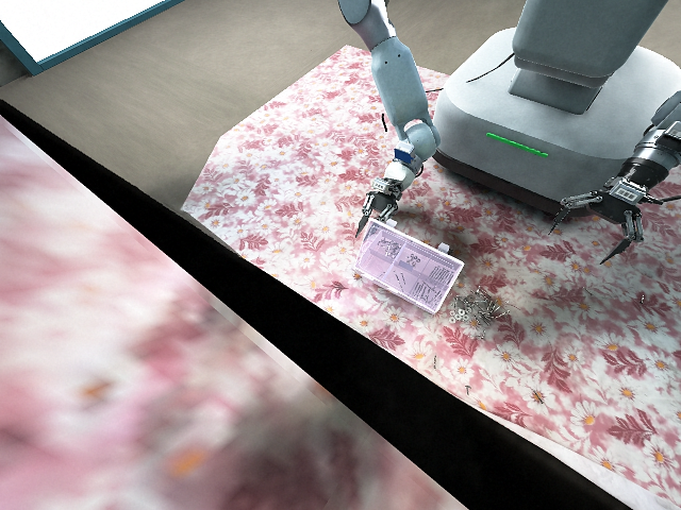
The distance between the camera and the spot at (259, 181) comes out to 1.09 m.
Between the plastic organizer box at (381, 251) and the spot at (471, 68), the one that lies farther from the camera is the spot at (471, 68).
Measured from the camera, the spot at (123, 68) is 1.60 m away.
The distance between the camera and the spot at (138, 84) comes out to 1.51 m.
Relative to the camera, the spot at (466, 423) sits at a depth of 0.66 m.
